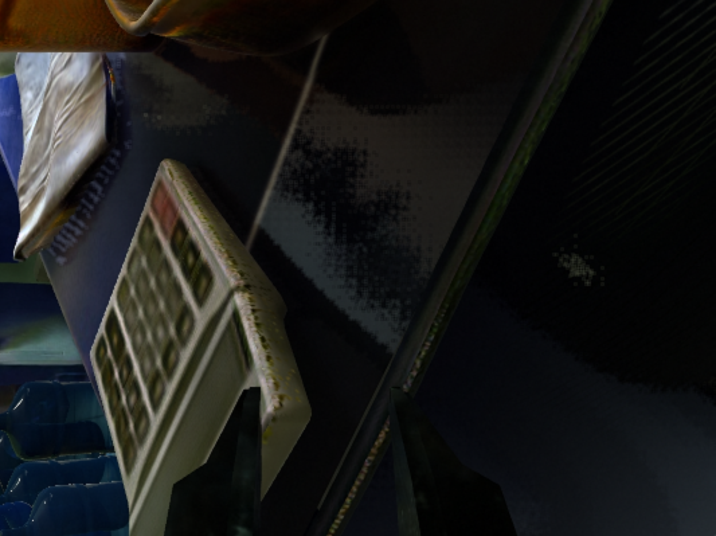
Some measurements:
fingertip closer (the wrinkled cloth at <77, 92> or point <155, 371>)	Point <155, 371>
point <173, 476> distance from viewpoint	23.5 centimetres
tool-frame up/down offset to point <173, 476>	Down 8.3 centimetres
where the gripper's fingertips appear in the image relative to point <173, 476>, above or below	Above
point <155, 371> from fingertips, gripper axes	Left 6.4 centimetres, then down 7.6 centimetres, then forward 11.2 centimetres
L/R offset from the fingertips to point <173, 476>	Left 4.8 centimetres
